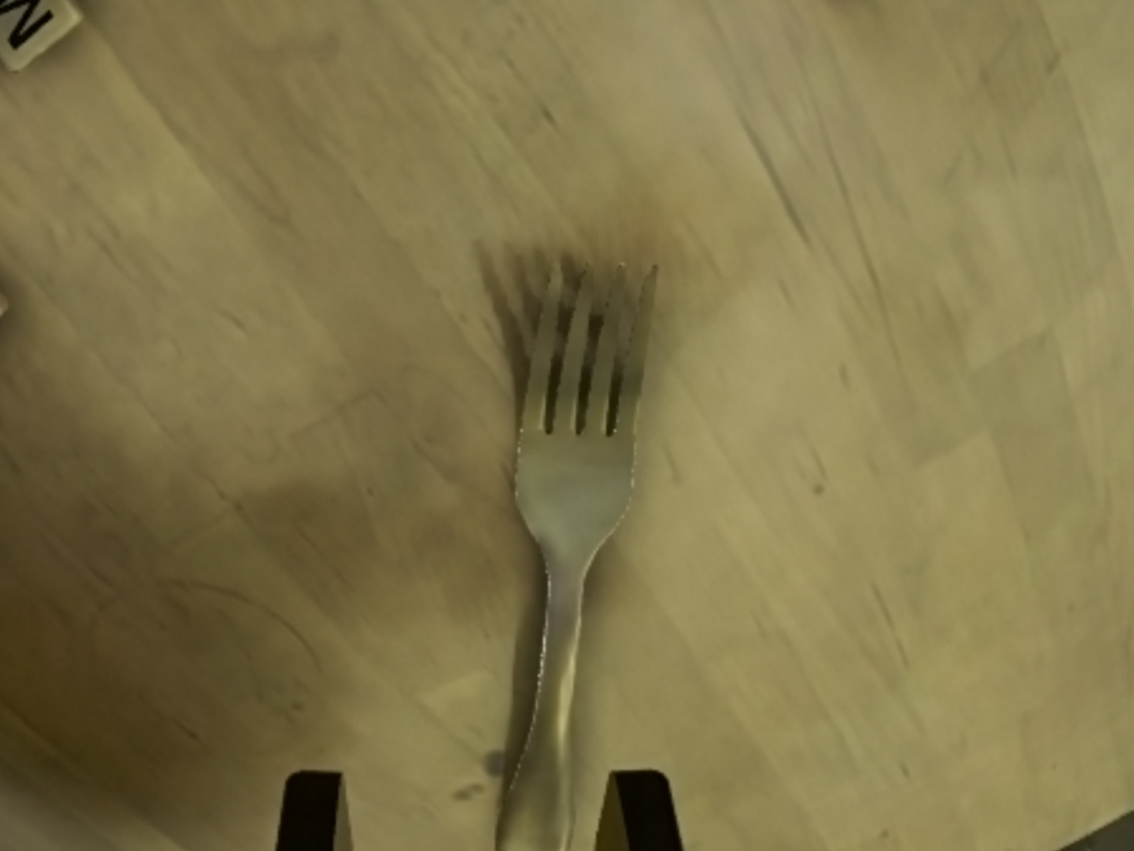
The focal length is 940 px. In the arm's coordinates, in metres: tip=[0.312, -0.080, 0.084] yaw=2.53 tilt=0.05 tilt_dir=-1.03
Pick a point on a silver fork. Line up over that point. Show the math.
Silver fork: pixel (579, 503)
Spot straight below the gripper: (481, 436)
Offset right in the picture ~ 0.023 m
Offset up in the picture ~ -0.016 m
Picture right, in the arm's axes = (cos(yaw), sin(yaw)) = (cos(2.53), sin(2.53)) = (-0.819, 0.574)
Picture up, in the arm's axes = (-sin(yaw), cos(yaw)) = (-0.574, -0.819)
Move = offset right * picture right + offset up * picture up = 0.023 * (-0.819, 0.574) + (-0.016) * (-0.574, -0.819) = (-0.010, 0.026) m
New position = tip + move = (0.312, -0.080) + (-0.010, 0.026) = (0.302, -0.054) m
Length of the move = sqrt((-0.010)**2 + 0.026**2) = 0.028 m
Lined up already (within 0.02 m)? 0.028 >= 0.02, so no
